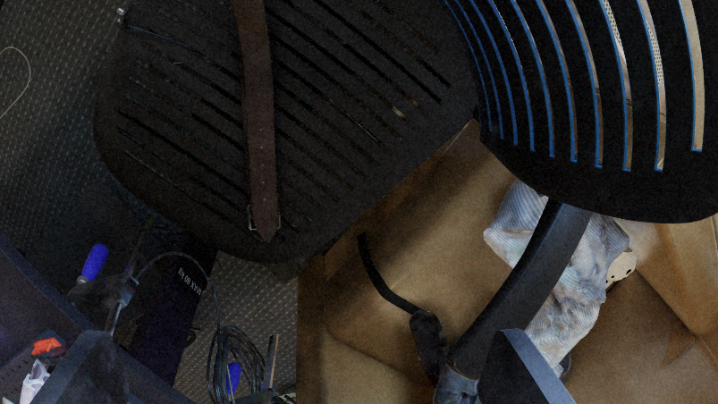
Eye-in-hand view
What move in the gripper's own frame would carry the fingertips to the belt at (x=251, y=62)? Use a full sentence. Relative to the gripper's fingertips, the belt at (x=251, y=62) is positioned 7.2 cm left, 9.5 cm up and 43.2 cm forward.
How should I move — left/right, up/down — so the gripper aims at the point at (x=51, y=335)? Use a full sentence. To line the gripper up with the point at (x=51, y=335), it should move 27.0 cm left and 16.8 cm down.
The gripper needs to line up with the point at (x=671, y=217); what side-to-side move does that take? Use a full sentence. Compared with the fingertips, the point at (x=671, y=217) sits off to the side by 22.4 cm right.
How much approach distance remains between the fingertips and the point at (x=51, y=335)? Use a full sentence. The fingertips would draw level with the point at (x=51, y=335) after a forward move of 18.4 cm.
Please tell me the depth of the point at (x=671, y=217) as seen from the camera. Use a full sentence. The estimated depth of the point at (x=671, y=217) from the camera is 15.2 cm.
